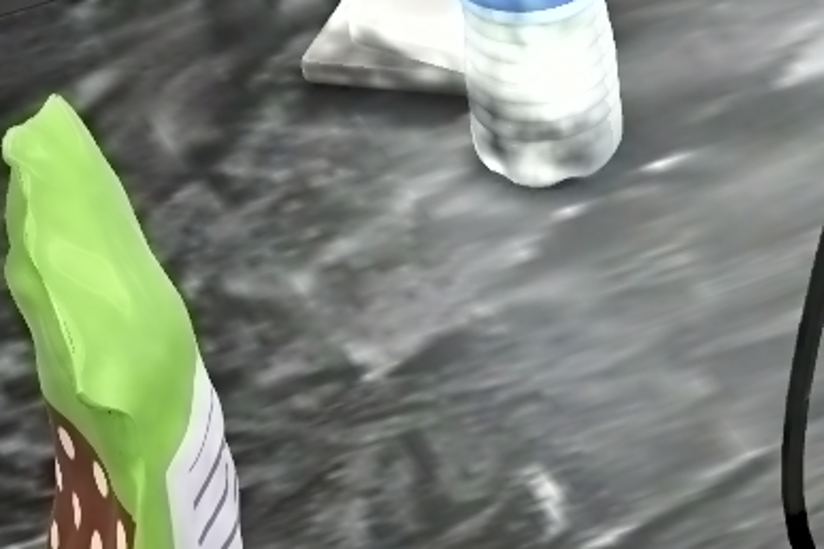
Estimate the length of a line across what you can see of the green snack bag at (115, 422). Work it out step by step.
Physical span ≈ 5.6 cm
Opposite edges: (53, 432), (221, 407)
Span in pixels = √((221 − 53)² + (432 − 407)²) = 170 px
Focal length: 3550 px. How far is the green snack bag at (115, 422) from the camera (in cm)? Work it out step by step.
Distance from the camera = focal length × physical span / span in pixels = 3550 × 5.6 / 170 = 116.9 cm
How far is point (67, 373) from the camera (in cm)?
110.6
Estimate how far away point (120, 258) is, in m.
1.150
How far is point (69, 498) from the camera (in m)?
1.199
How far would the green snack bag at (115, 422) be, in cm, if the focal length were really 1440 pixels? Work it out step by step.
Distance from the camera = focal length × physical span / span in pixels = 1440 × 5.6 / 170 = 47.4 cm
